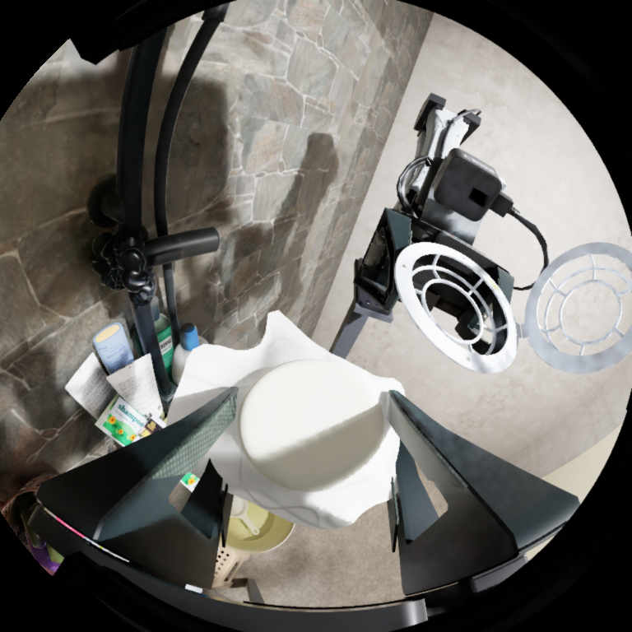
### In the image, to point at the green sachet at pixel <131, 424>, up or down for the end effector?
To aim directly at the green sachet at pixel <131, 424>, the end effector must shift, in its own camera frame, down.

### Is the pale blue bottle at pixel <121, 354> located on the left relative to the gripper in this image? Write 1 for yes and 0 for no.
1

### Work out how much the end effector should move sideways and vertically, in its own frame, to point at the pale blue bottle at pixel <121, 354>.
To center the pale blue bottle at pixel <121, 354> on the tool axis, the gripper moves 29.7 cm left and 11.2 cm down.

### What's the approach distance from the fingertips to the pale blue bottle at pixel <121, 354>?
Along the gripper's pointing direction, the pale blue bottle at pixel <121, 354> lies ahead of the fingertips by 17.9 cm.

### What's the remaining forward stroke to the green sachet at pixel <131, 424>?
In the gripper's forward direction, the gap from the tips to the green sachet at pixel <131, 424> measures 13.3 cm.

